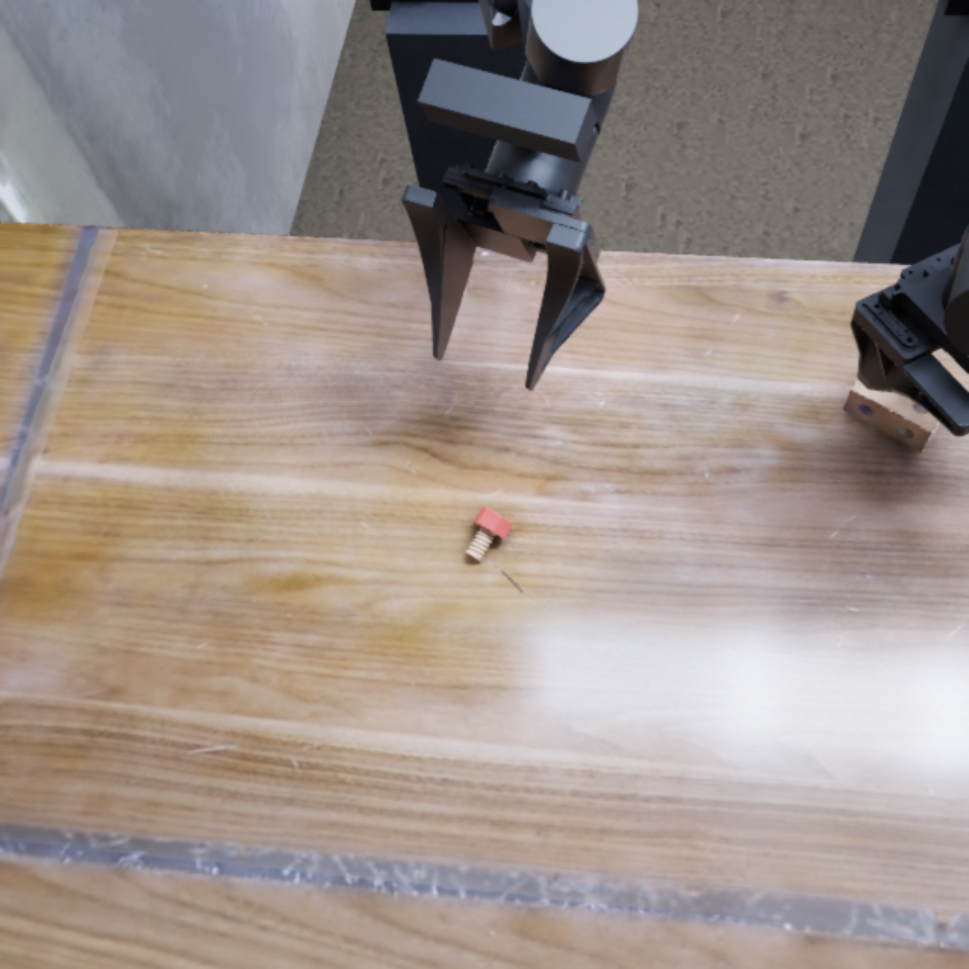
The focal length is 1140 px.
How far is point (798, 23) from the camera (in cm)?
211.7
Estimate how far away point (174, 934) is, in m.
0.702
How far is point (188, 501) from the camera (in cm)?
82.8
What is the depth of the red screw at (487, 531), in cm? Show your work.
Real span ≈ 3.4 cm
Opposite edges: (472, 556), (498, 514)
Apparent span = √((498 − 472)² + (556 − 514)²) = 49 px
Distance from the camera = focal length × real span ÷ apparent span = 1140 × 3.4 ÷ 49 = 79.1 cm
